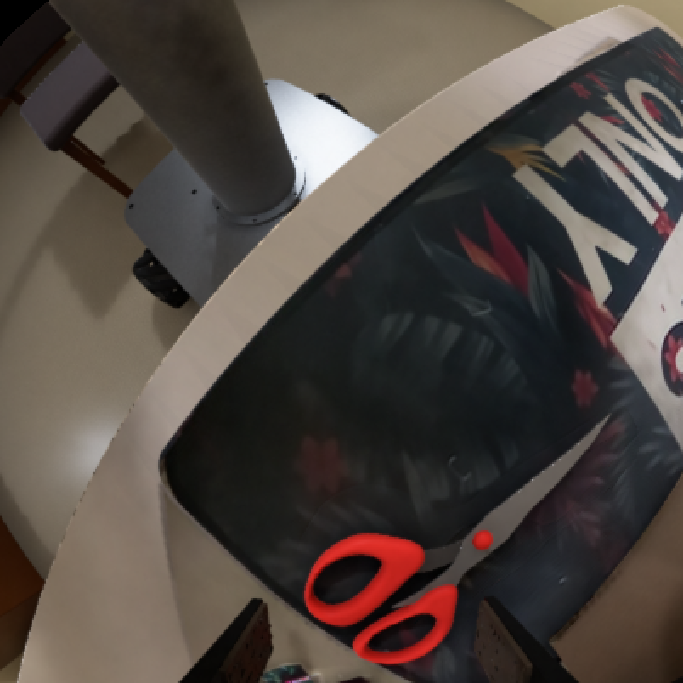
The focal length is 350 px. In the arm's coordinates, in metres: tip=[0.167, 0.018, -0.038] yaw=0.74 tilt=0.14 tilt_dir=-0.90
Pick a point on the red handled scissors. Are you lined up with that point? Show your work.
Red handled scissors: at (386, 549)
Spot straight below the gripper: (373, 609)
Gap right in the picture ≈ 0.005 m
Gap up in the picture ≈ 0.031 m
Picture right, in the arm's axes = (cos(yaw), sin(yaw)) = (cos(0.74), sin(0.74)) = (0.738, 0.674)
Picture up, in the arm's axes = (-sin(yaw), cos(yaw)) = (-0.674, 0.738)
Move = gap right · picture right + gap up · picture up = 0.005 · (0.738, 0.674) + 0.031 · (-0.674, 0.738) = (-0.017, 0.026) m
New position = tip + move = (0.167, 0.018) + (-0.017, 0.026) = (0.150, 0.044) m
Length of the move = √((-0.017)² + 0.026²) = 0.031 m
Lined up (within 0.02 m)? 0.031 ≥ 0.02, so no
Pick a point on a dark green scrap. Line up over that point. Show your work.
Dark green scrap: at (282, 673)
Spot straight below the gripper: (373, 609)
Gap right in the picture ≈ -0.046 m
Gap up in the picture ≈ -0.055 m
Picture right, in the arm's axes = (cos(yaw), sin(yaw)) = (cos(0.74), sin(0.74)) = (0.738, 0.674)
Picture up, in the arm's axes = (-sin(yaw), cos(yaw)) = (-0.674, 0.738)
Move = gap right · picture right + gap up · picture up = -0.046 · (0.738, 0.674) + (-0.055) · (-0.674, 0.738) = (0.003, -0.072) m
New position = tip + move = (0.167, 0.018) + (0.003, -0.072) = (0.170, -0.054) m
Length of the move = √(0.003² + (-0.072)²) = 0.072 m
Already lined up (within 0.02 m)? 0.072 ≥ 0.02, so no
